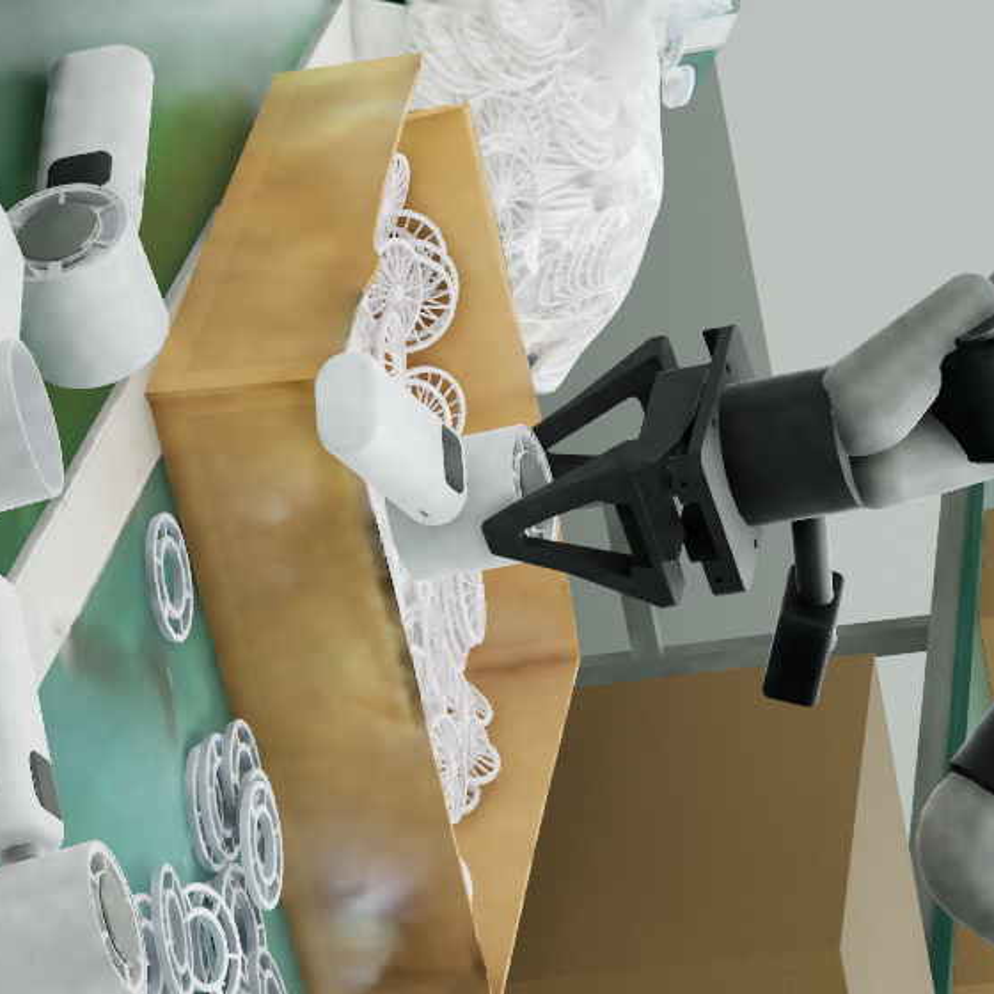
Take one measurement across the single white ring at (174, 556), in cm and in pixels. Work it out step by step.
True span ≈ 5.2 cm
Edge pixels: (160, 513), (177, 642)
Span in pixels = √((177 - 160)² + (642 - 513)²) = 130 px
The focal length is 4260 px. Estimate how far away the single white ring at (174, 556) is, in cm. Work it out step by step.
Distance = focal length × true span / span in pixels = 4260 × 5.2 / 130 = 170.4 cm
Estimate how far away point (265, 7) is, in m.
2.025
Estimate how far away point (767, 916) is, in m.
3.520
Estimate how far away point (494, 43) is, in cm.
220.7
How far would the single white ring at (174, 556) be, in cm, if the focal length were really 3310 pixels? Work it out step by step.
Distance = focal length × true span / span in pixels = 3310 × 5.2 / 130 = 132.4 cm
